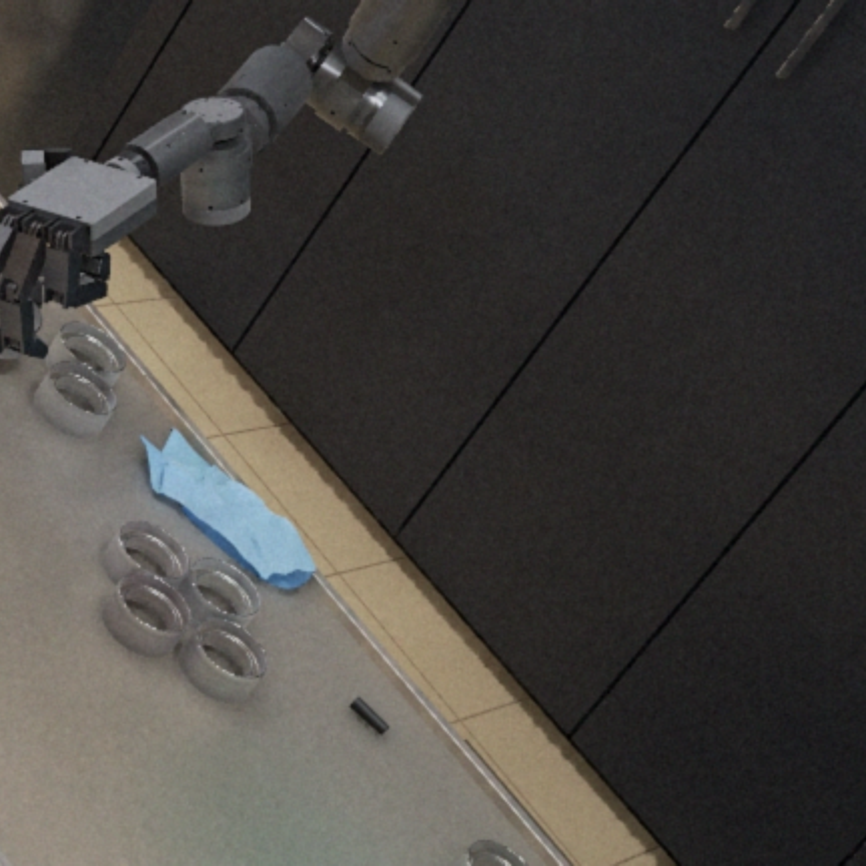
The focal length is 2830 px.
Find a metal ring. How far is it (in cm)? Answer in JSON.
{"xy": [235, 690], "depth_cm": 240.3}
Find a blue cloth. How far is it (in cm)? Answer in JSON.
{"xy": [273, 546], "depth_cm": 257.4}
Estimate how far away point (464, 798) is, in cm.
248.4
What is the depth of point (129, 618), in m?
2.385
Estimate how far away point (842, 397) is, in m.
3.700
